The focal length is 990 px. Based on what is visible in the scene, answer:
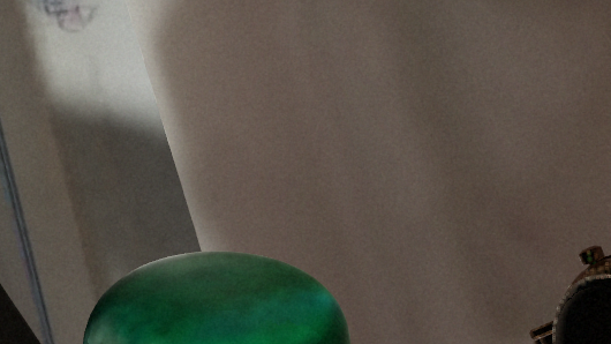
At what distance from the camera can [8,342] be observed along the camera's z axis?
14.4 cm

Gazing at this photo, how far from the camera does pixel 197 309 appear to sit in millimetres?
92

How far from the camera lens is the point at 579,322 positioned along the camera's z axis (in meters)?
0.203

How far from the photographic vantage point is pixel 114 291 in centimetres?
9.8

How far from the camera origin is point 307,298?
0.318ft

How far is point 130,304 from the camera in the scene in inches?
3.71

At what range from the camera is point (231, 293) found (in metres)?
0.095

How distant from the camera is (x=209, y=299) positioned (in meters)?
0.094

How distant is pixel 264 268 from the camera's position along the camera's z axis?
0.101 m

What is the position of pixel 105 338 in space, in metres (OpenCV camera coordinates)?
(-0.019, 0.015, 0.091)
